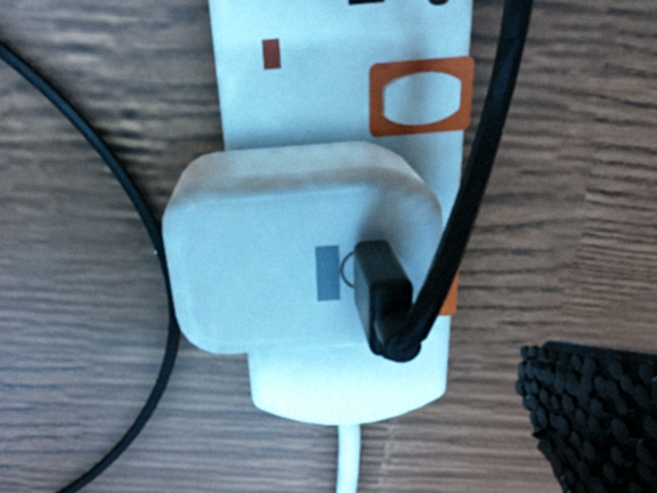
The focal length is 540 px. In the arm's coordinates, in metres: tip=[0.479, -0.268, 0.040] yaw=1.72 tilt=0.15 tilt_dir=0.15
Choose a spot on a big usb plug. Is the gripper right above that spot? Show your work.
Big usb plug: at (384, 299)
Spot straight below the gripper: (248, 277)
Offset right in the picture ≈ 0.024 m
Offset up in the picture ≈ 0.007 m, ignoring height (the point only appears below the landing spot because of the viewpoint)
Picture right, in the arm's axes = (cos(yaw), sin(yaw)) = (cos(1.72), sin(1.72)) = (-0.149, 0.989)
Picture up, in the arm's axes = (-sin(yaw), cos(yaw)) = (-0.989, -0.149)
Move = offset right × picture right + offset up × picture up = 0.024 × (-0.149, 0.989) + 0.007 × (-0.989, -0.149) = (-0.010, 0.023) m
Target = tip + move = (0.479, -0.268) + (-0.010, 0.023) = (0.469, -0.245) m
Length of the move = √((-0.010)² + 0.023²) = 0.025 m
Lined up (within 0.02 m)? 0.025 ≥ 0.02, so no
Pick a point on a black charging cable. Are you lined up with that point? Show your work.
Black charging cable: at (521, 10)
Spot straight below the gripper: (248, 277)
Offset right in the picture ≈ 0.043 m
Offset up in the picture ≈ 0.052 m
Picture right, in the arm's axes = (cos(yaw), sin(yaw)) = (cos(1.72), sin(1.72)) = (-0.149, 0.989)
Picture up, in the arm's axes = (-sin(yaw), cos(yaw)) = (-0.989, -0.149)
Move = offset right × picture right + offset up × picture up = 0.043 × (-0.149, 0.989) + 0.052 × (-0.989, -0.149) = (-0.058, 0.035) m
Target = tip + move = (0.479, -0.268) + (-0.058, 0.035) = (0.421, -0.233) m
Length of the move = √((-0.058)² + 0.035²) = 0.068 m
Lined up (within 0.02 m)? 0.068 ≥ 0.02, so no
